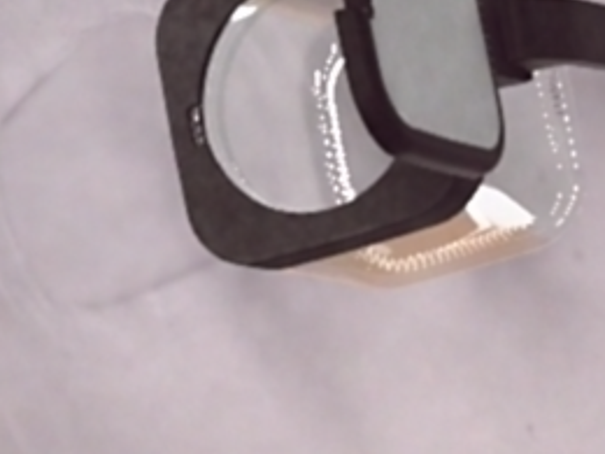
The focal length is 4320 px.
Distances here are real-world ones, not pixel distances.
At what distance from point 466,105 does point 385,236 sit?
62 millimetres

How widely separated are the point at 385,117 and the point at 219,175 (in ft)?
0.36

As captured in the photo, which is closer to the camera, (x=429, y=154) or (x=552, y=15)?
(x=429, y=154)

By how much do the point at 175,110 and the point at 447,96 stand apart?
10.0 centimetres

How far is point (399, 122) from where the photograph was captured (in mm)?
933

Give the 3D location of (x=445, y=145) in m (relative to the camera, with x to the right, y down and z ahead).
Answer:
(0.032, -0.018, 0.953)

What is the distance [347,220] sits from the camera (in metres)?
1.02

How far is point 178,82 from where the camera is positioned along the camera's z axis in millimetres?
1040

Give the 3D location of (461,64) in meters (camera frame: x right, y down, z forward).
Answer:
(0.036, -0.037, 0.975)

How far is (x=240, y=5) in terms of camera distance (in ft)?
3.40

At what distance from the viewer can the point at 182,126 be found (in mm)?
1038

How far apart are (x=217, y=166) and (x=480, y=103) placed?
0.08 m

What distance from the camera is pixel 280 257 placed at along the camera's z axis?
1.02 meters

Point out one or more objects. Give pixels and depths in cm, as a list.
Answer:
- clear jar [438,61]: 96.2 cm

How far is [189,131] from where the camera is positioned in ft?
3.40

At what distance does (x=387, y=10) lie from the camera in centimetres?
94.3
